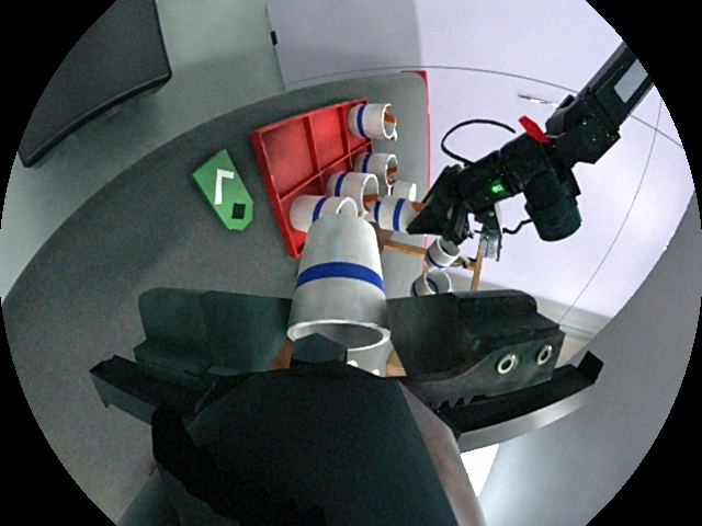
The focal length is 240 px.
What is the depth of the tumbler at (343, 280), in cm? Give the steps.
Physical size: about 4.4 cm
Endpoints: (298, 273), (383, 287)
Size in pixels = sqrt((383 - 298)^2 + (287 - 273)^2) = 86 px
Distance = focal length * physical size / size in pixels = 240 * 4.4 / 86 = 12.3 cm
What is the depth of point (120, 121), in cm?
47.7
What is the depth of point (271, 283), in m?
0.286
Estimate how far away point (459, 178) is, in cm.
24.8
